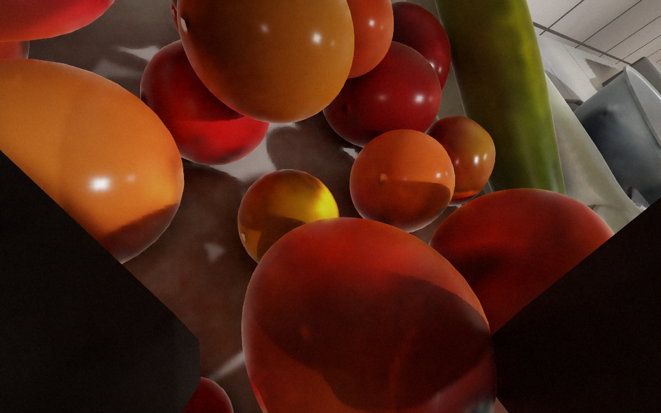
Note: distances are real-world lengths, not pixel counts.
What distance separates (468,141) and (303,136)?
11.0cm

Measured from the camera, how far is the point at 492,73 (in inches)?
10.61

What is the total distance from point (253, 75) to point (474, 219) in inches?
4.44

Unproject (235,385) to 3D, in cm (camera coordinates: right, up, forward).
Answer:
(-3.9, -7.4, 14.5)

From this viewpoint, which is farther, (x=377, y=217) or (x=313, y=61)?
(x=377, y=217)

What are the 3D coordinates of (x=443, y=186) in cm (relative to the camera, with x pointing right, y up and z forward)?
(6.2, 1.1, 19.2)

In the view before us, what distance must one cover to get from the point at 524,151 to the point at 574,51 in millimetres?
1171

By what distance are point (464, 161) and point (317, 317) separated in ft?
0.625

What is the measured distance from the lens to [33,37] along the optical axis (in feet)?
0.276

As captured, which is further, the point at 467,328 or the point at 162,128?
the point at 162,128

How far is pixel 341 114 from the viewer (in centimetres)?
22.0

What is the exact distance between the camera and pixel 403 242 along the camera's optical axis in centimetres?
9.1

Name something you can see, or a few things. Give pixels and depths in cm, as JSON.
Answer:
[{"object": "tomato", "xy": [390, 171], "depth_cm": 18.5}]

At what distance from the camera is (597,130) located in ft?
2.001

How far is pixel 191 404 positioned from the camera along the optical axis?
0.110 meters

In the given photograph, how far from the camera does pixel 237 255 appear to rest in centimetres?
17.1

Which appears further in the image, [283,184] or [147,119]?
[283,184]

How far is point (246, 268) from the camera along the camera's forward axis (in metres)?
0.171
